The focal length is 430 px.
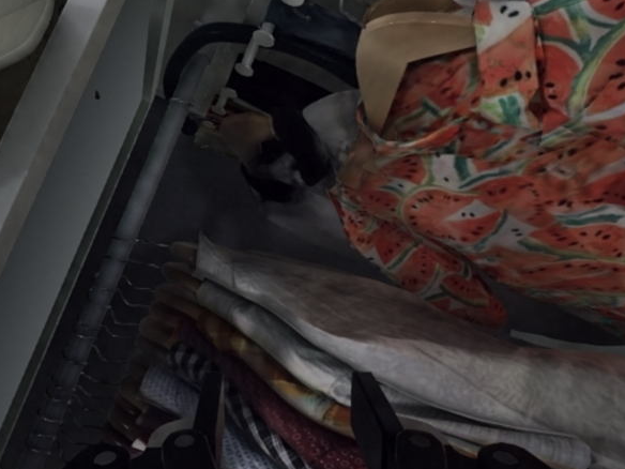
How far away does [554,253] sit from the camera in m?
0.497

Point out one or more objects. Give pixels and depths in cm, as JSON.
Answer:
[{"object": "dark red shirt", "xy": [335, 450], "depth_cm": 34.7}, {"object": "plaid shirt", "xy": [328, 415], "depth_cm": 36.2}, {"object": "grey shirt", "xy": [250, 316], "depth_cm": 42.7}, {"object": "black curved tube", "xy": [198, 35], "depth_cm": 45.6}, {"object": "pale white shirt", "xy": [483, 375], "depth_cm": 38.7}]

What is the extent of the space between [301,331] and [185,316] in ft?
0.501

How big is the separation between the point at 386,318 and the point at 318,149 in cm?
23.9

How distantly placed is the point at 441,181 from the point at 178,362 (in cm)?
33.6

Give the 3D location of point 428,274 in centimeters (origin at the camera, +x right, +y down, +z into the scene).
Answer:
(14.7, 5.3, 60.0)

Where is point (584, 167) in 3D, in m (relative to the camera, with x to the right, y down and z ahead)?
(0.222, -0.057, 0.394)

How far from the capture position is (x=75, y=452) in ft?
2.332

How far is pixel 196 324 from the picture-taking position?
0.462m

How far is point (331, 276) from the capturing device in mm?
479

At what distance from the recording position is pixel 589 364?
16.31 inches

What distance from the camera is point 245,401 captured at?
39.8 cm

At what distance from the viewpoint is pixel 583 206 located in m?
0.431

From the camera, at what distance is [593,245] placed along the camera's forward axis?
0.465m

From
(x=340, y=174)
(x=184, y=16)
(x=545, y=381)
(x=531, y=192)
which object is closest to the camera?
(x=545, y=381)

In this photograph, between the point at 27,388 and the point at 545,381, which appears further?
the point at 27,388

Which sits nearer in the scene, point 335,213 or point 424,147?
point 424,147

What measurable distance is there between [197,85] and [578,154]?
1.339 ft
